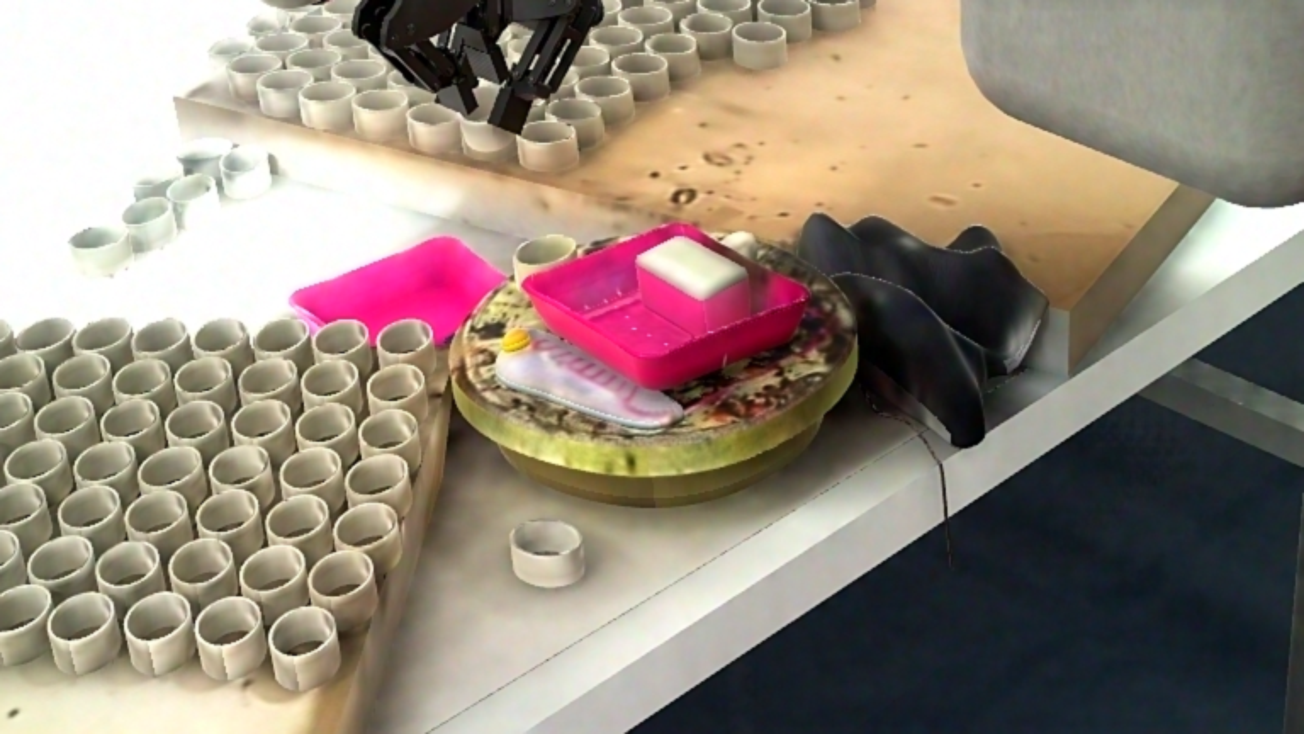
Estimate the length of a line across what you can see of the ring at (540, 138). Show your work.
Real size ≈ 3.3 cm
Opposite edges: (518, 146), (576, 146)
Size in pixels = 576 - 518 = 58 px
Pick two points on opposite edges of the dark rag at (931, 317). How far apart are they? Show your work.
Real size ≈ 13.3 cm
Opposite edges: (796, 250), (1020, 362)
Size in pixels = √((1020 - 796)² + (362 - 250)²) = 250 px
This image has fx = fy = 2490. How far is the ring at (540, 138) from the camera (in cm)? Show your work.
Depth = focal length × real size / size in pixels = 2490 × 3.3 / 58 = 141.7 cm
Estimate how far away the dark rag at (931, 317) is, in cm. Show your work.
Depth = focal length × real size / size in pixels = 2490 × 13.3 / 250 = 132.5 cm
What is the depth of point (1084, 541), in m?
2.435
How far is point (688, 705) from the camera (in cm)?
227.2
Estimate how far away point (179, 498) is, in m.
1.131
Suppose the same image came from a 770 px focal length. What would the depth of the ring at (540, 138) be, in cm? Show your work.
Depth = focal length × real size / size in pixels = 770 × 3.3 / 58 = 43.8 cm
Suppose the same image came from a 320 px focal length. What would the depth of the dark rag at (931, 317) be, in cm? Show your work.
Depth = focal length × real size / size in pixels = 320 × 13.3 / 250 = 17.0 cm
